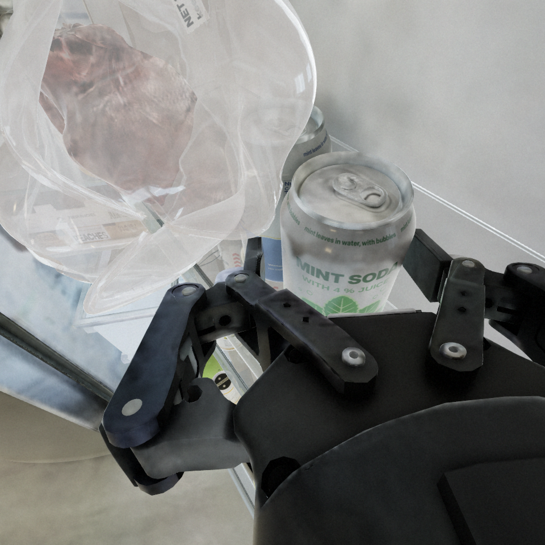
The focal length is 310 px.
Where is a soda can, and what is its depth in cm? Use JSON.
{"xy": [339, 233], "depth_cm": 12.7}
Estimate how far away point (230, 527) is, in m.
0.989
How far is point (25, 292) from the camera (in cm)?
63.8
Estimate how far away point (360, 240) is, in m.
0.127
